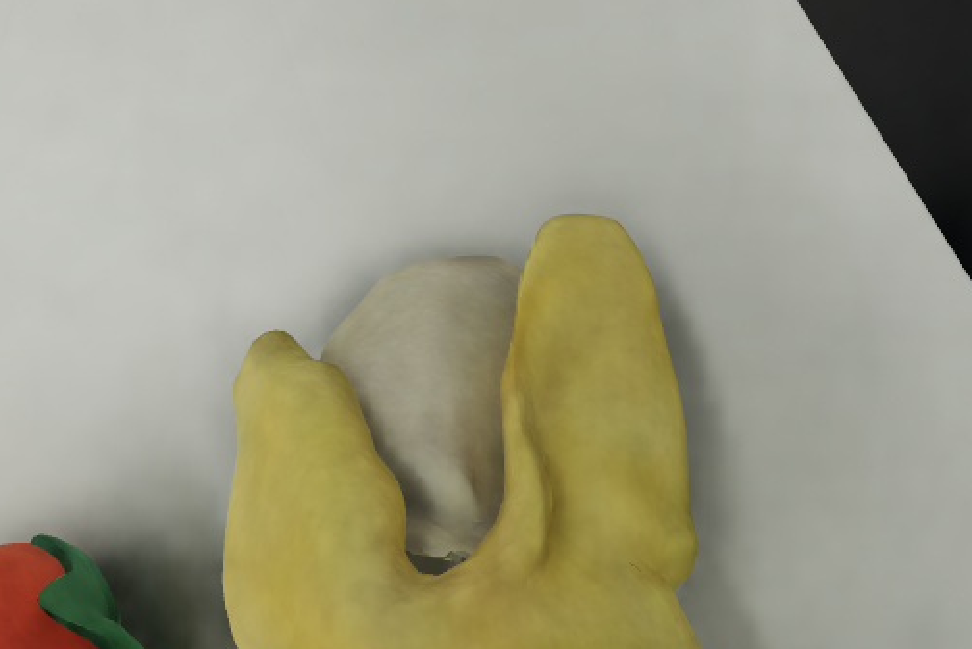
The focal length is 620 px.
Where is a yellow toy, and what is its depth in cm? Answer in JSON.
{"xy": [385, 644], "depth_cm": 6.4}
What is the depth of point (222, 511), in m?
0.121
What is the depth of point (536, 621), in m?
0.072
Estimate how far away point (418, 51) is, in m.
0.146
